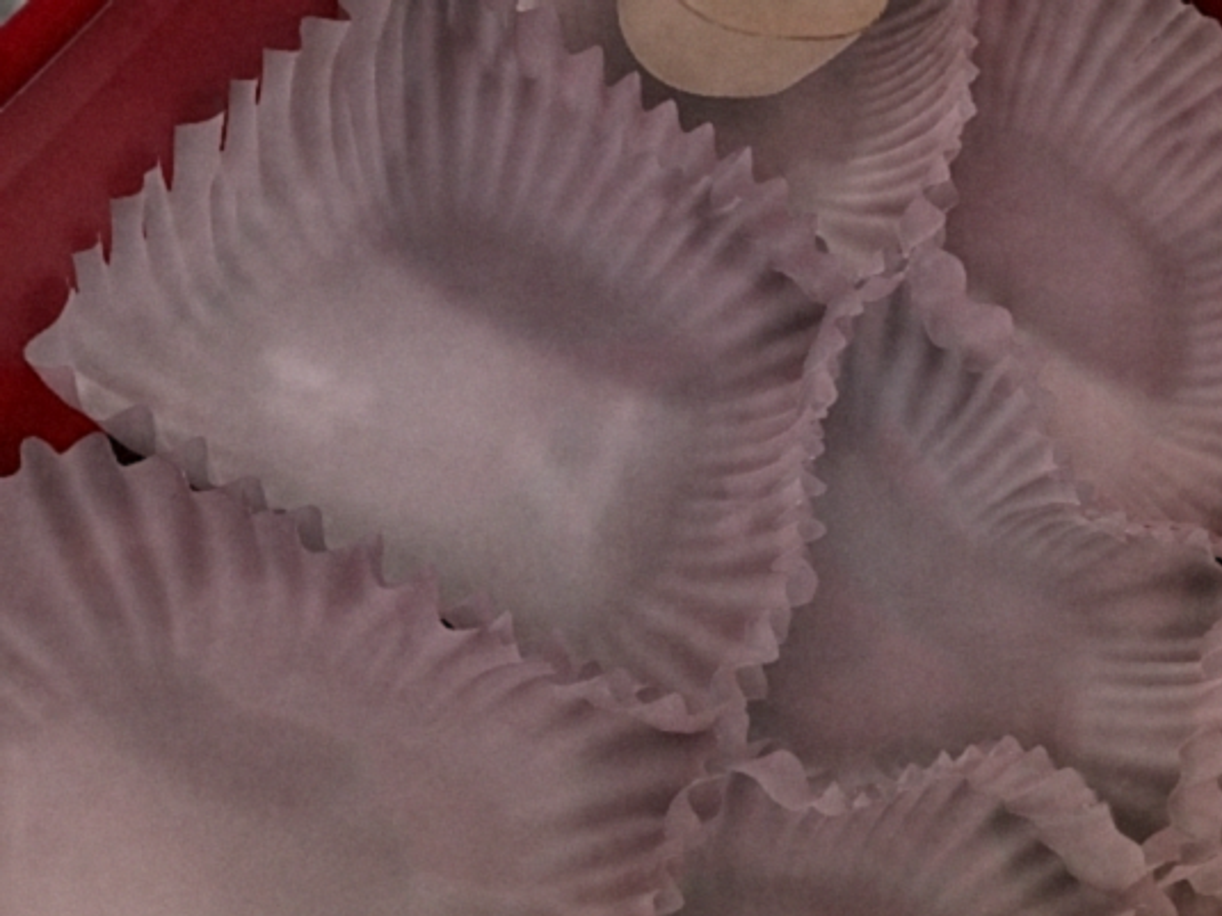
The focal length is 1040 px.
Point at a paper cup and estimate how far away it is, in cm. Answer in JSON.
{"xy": [595, 453], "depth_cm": 11.8}
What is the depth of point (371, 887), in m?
0.097
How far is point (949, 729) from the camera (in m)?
0.127
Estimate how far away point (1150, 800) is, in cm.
12.3
